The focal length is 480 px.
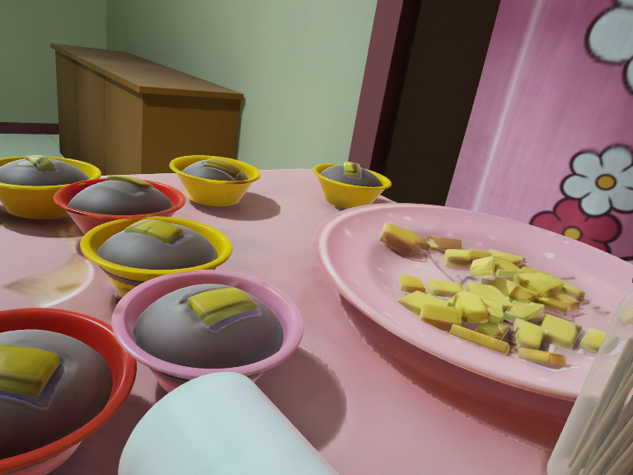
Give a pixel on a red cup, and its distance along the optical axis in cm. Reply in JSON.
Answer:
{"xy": [112, 350], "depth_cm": 17.8}

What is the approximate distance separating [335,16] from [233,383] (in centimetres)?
160.1

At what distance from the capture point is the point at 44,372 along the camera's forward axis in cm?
14.8

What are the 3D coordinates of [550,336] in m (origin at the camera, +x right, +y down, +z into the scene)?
(0.129, 0.055, 0.265)

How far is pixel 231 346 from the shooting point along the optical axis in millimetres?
184

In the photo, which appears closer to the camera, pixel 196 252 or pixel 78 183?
pixel 196 252

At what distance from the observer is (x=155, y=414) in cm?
12.8

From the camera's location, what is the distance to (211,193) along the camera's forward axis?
15.37 inches

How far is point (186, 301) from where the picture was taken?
7.74 inches

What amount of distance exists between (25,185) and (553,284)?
0.35 meters

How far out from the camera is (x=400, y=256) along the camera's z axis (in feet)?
1.13

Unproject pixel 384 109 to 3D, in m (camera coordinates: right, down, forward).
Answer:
(0.187, -0.352, 1.316)

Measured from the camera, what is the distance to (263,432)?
12.2cm

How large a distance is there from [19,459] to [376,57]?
4.326 ft

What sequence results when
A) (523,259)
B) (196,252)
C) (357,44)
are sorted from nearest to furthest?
(196,252) < (523,259) < (357,44)

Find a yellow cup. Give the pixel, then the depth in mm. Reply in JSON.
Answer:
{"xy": [208, 191], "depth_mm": 389}

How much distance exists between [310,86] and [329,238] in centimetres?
147.5

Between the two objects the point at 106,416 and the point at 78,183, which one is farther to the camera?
the point at 78,183

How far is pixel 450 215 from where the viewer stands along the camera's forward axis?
1.330 ft
